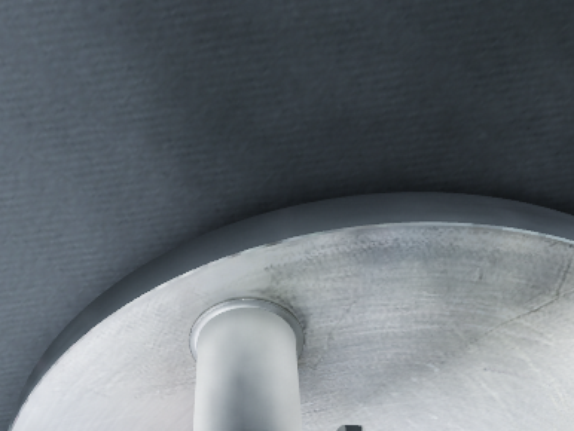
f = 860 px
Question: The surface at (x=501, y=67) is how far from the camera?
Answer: 11.3 cm

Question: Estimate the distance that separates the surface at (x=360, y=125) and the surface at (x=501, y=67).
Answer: 2.0 cm

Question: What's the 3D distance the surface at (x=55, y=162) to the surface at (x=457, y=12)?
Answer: 5.7 cm

